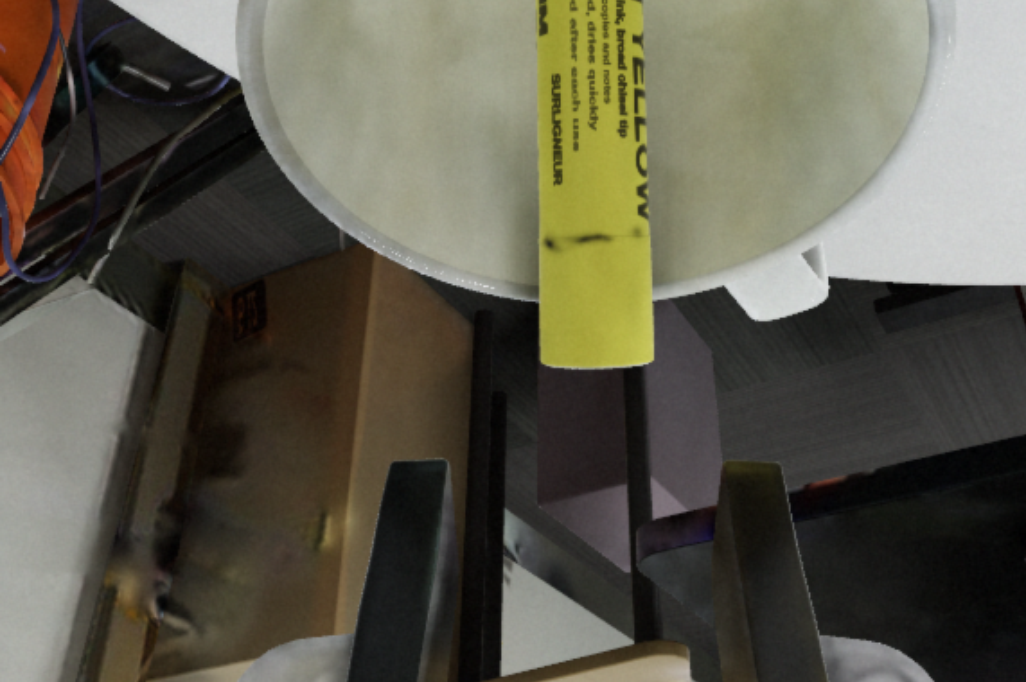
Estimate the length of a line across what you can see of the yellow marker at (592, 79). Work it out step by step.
Actual size ≈ 1.7 cm
Opposite edges: (537, 81), (645, 78)
Size in the image = √((645 − 537)² + (81 − 78)²) = 108 px
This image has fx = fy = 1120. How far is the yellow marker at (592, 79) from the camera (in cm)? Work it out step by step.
Distance = focal length × actual size ÷ size in the image = 1120 × 1.7 ÷ 108 = 17.6 cm
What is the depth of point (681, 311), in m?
1.634
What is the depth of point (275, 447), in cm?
136.6
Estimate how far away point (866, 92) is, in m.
0.168
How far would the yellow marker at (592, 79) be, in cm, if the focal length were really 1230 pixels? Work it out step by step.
Distance = focal length × actual size ÷ size in the image = 1230 × 1.7 ÷ 108 = 19.4 cm
